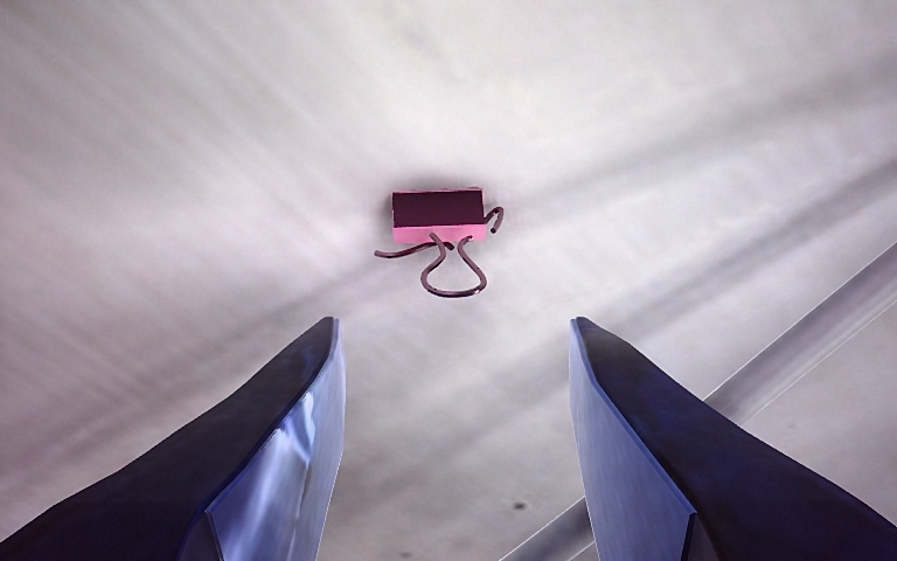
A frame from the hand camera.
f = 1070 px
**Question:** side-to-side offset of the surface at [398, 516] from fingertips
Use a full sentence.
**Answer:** The off-center distance of the surface at [398, 516] from the gripper centerline is 1.3 centimetres left.

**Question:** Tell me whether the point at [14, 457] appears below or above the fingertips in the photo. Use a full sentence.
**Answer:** The point at [14, 457] appears below the fingertips in the photo.

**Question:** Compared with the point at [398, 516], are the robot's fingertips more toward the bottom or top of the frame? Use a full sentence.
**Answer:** The robot's fingertips are closer to the top edge than the point at [398, 516].

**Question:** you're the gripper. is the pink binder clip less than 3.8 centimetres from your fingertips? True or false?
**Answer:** true

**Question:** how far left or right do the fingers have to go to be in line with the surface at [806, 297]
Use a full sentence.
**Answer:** Relative to the jaws, the side-to-side position of the surface at [806, 297] is 6.6 centimetres right.

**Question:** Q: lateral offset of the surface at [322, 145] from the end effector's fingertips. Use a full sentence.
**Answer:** Measured sideways from the fingers, the position of the surface at [322, 145] is 2.1 centimetres left.

